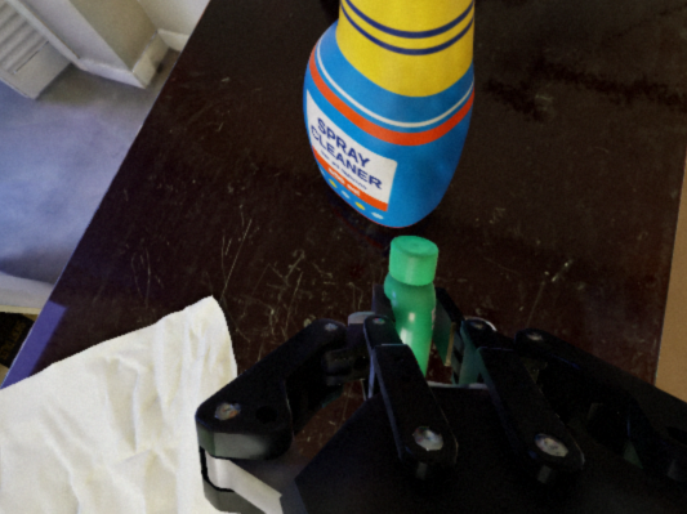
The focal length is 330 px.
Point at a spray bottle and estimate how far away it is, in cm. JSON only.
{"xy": [413, 93], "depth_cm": 14.2}
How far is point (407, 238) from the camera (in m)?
0.155
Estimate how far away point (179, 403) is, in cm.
25.8
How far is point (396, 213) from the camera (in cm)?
23.6
